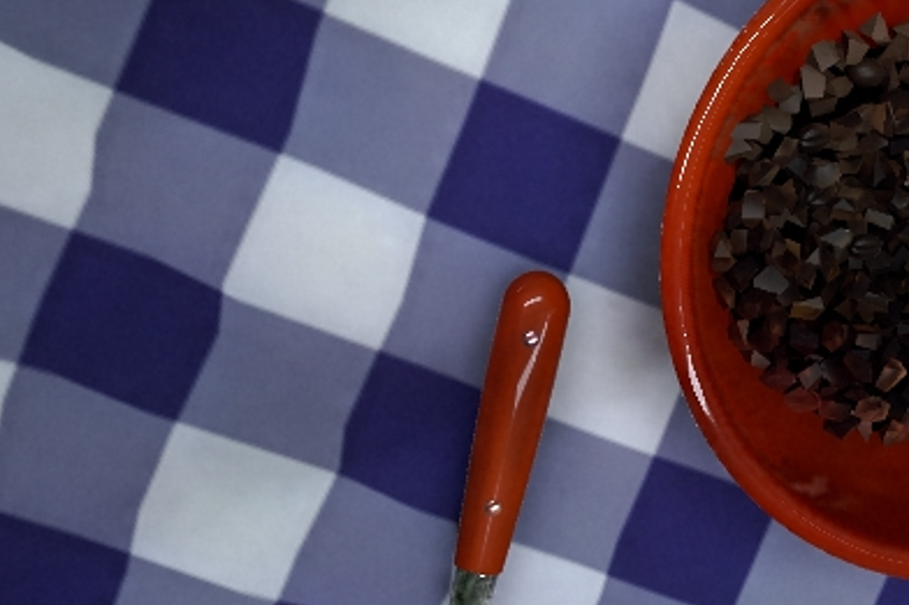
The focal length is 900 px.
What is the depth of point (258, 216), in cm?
24.6
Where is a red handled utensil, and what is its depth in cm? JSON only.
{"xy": [511, 423], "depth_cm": 25.2}
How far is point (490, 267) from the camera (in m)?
0.256
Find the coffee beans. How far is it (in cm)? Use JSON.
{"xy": [868, 369], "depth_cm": 25.1}
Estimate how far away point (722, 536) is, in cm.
27.8
